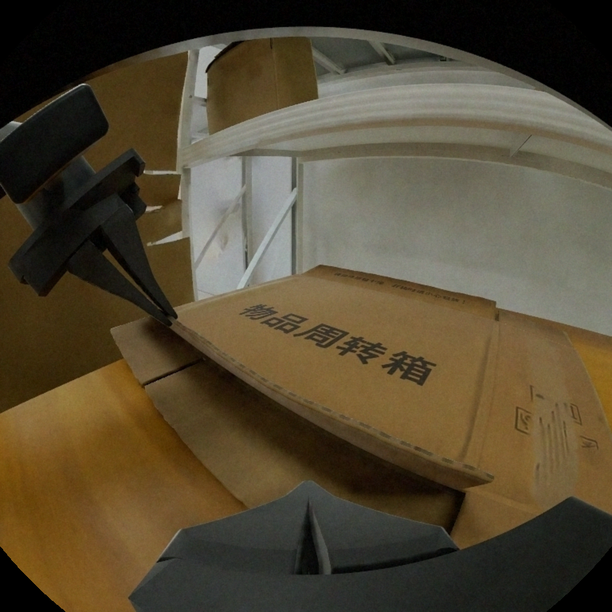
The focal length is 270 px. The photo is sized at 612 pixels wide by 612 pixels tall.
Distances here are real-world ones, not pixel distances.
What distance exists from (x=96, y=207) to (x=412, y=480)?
0.727 feet

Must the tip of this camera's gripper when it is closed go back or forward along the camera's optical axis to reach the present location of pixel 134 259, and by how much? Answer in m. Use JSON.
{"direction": "forward", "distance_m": 0.039}

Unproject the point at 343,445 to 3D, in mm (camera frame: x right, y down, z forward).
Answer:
(21, 79, 136)

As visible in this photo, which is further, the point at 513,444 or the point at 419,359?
the point at 419,359

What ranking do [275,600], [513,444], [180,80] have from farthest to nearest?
[180,80], [513,444], [275,600]

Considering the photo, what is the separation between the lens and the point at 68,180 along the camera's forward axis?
0.318ft

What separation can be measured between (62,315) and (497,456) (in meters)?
0.670

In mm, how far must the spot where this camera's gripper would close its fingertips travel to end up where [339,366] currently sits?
117

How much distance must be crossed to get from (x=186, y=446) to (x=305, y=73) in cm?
69.6

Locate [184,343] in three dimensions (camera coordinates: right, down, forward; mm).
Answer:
(-118, 37, 240)

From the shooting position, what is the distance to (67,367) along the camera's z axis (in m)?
0.409

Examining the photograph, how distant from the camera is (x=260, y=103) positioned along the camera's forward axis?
1.484ft

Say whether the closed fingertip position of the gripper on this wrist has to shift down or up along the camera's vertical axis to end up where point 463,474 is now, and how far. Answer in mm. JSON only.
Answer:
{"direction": "up", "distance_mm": 27}

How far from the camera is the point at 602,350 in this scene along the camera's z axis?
8.13 inches

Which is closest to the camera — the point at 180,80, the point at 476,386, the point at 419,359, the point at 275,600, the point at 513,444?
the point at 275,600

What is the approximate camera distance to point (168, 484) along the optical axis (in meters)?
0.107

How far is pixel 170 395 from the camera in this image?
16.9 centimetres

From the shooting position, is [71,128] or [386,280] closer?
[71,128]

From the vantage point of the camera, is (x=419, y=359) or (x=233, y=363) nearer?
(x=233, y=363)

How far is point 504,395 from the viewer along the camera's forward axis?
0.154 metres

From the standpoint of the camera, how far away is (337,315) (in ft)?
0.972

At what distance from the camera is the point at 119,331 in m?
0.246

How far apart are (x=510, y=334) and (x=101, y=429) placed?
0.402 meters

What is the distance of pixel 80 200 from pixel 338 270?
425mm

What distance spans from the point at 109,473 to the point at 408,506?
161mm

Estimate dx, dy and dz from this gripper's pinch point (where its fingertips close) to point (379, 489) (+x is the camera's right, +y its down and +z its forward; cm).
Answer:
(3.5, 1.4, 1.6)

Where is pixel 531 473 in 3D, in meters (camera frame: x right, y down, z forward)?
(0.123, 0.092, 0.089)
